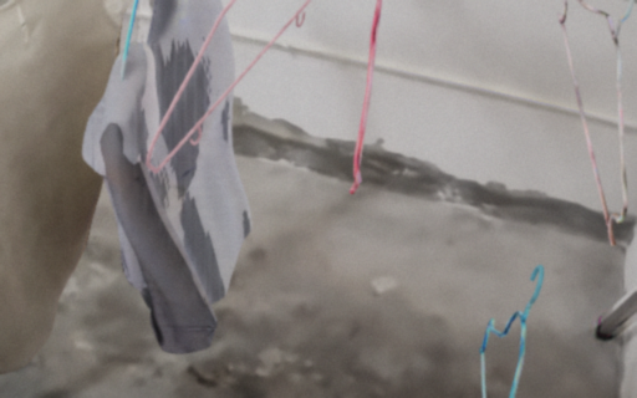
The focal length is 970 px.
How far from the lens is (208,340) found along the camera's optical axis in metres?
1.425

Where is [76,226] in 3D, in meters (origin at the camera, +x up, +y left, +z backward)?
(-0.044, 0.379, -1.516)

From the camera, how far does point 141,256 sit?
1.182 metres

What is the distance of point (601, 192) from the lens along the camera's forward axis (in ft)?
3.282

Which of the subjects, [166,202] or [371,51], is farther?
[166,202]

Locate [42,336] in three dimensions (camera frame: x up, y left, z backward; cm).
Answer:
(-20.7, 41.4, -145.3)

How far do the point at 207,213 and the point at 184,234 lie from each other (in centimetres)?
6.0

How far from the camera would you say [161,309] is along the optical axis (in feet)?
4.303

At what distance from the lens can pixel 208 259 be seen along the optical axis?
1.424 m

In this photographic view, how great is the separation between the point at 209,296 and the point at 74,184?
26.7 centimetres

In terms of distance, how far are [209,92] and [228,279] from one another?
41.7 cm

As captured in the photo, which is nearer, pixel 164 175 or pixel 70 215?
pixel 164 175

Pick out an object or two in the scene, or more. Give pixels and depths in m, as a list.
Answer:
- pinkish red hanger (378,4): 1.003 m
- metal clothes rack (616,317): 2.134 m
- light blue hanger (531,301): 1.111 m
- pale hanger (618,222): 0.935 m

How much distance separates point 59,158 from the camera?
1356 millimetres

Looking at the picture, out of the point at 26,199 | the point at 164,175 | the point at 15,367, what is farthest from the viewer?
the point at 15,367

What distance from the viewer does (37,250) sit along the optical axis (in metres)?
1.387

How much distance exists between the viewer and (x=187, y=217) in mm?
1307

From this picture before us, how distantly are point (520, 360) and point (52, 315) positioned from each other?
0.741 metres
